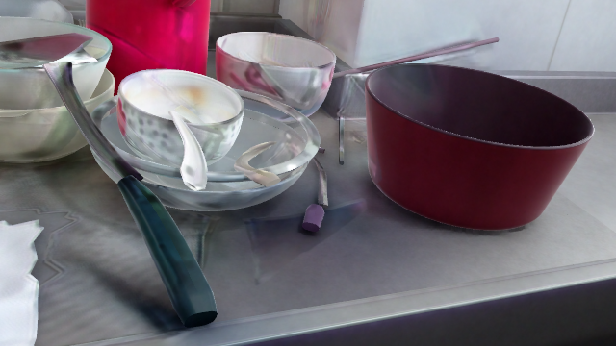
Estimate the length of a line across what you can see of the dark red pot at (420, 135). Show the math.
True size ≈ 17.6 cm
Opposite edges: (365, 122), (568, 173)
Size in pixels = √((568 − 365)² + (173 − 122)²) = 209 px
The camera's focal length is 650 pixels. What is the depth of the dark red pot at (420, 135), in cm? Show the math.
Distance = focal length × true size ÷ size in pixels = 650 × 17.6 ÷ 209 = 54.7 cm
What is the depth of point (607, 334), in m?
0.558
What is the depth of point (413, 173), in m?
0.546
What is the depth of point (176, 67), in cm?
64.3
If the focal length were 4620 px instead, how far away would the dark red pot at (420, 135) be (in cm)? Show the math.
Distance = focal length × true size ÷ size in pixels = 4620 × 17.6 ÷ 209 = 389.1 cm
